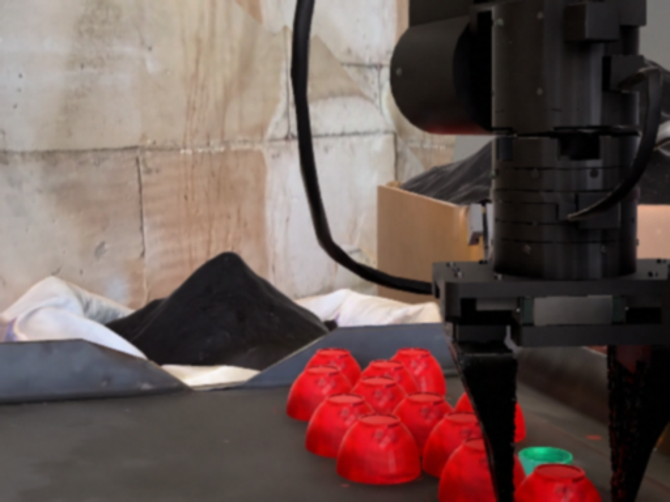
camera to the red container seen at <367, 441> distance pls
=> 530 millimeters
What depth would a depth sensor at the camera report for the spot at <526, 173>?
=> 425 millimeters
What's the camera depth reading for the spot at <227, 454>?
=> 570 millimeters
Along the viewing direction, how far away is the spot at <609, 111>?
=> 417 millimeters
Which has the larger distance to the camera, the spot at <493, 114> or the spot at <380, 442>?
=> the spot at <380, 442>
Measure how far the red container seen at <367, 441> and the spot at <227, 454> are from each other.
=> 82 millimeters
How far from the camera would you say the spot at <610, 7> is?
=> 399 millimeters
